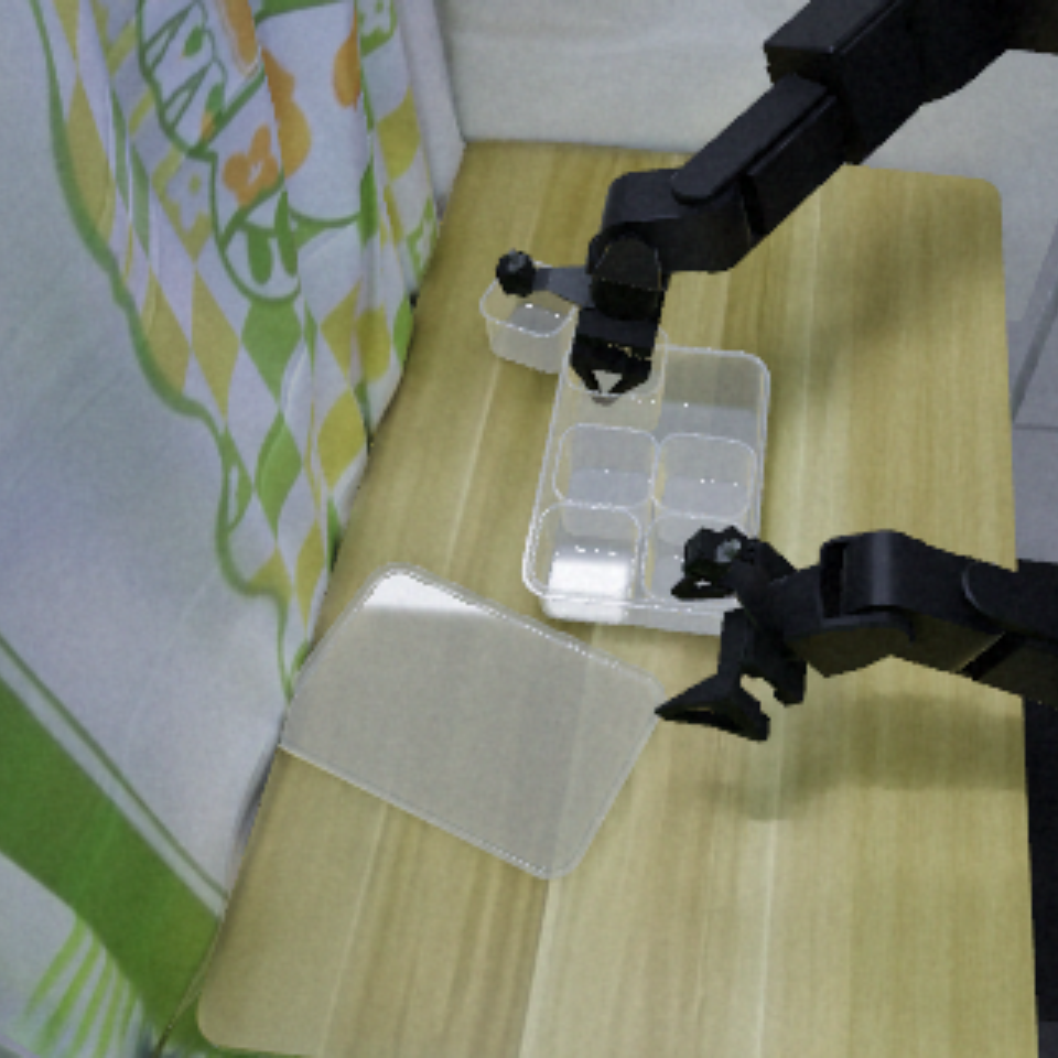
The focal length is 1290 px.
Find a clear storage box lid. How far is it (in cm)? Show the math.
Location: (398, 725)
Opposite edges: (321, 638), (621, 788)
Apparent size = √((621 - 321)² + (788 - 638)²) = 335 px
Physical size ≈ 28.5 cm
Depth = focal length × physical size / apparent size = 1290 × 28.5 / 335 = 109.7 cm
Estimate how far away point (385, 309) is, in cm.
116.6
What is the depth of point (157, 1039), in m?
0.91
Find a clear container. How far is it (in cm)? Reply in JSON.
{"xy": [600, 471], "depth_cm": 118.6}
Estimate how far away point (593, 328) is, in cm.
104.6
